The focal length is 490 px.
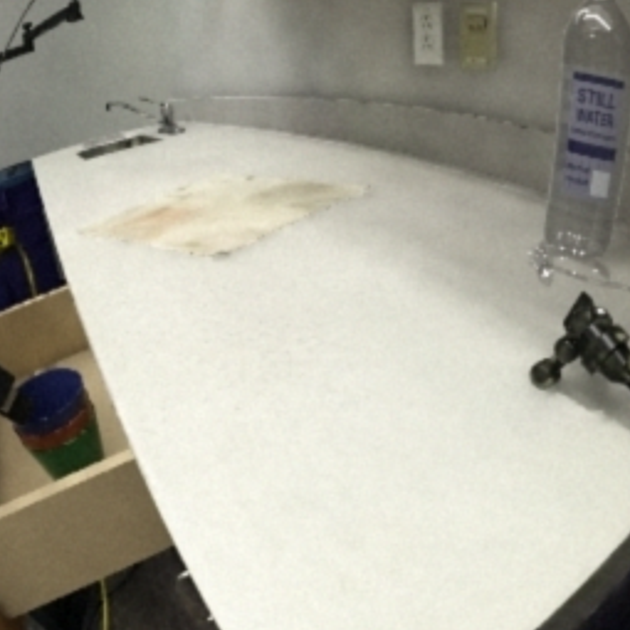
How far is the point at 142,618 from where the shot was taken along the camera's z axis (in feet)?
3.138

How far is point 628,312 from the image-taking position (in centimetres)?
35.7

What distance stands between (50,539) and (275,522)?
8.79 inches

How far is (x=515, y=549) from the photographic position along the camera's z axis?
17.9 centimetres

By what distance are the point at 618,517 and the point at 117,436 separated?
0.475m

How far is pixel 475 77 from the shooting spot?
70.3 cm

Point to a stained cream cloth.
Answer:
(211,206)

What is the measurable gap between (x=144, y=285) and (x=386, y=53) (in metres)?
0.694

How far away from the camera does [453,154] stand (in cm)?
77.9

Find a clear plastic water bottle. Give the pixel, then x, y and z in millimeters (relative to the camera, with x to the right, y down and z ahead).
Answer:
(574, 221), at (253, -103, 436)

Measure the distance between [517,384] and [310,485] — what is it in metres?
0.145

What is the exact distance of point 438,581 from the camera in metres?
0.169

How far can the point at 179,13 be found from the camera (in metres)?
1.623

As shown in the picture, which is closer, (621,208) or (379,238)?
(379,238)

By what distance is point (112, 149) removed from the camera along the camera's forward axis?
5.352 feet

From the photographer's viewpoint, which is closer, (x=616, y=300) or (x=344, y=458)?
(x=344, y=458)

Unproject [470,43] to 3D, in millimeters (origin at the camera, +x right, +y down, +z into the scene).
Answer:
(238, -442, 678)

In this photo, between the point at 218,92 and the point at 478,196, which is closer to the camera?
the point at 478,196

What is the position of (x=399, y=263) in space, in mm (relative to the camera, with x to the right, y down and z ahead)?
(76, -48, 441)
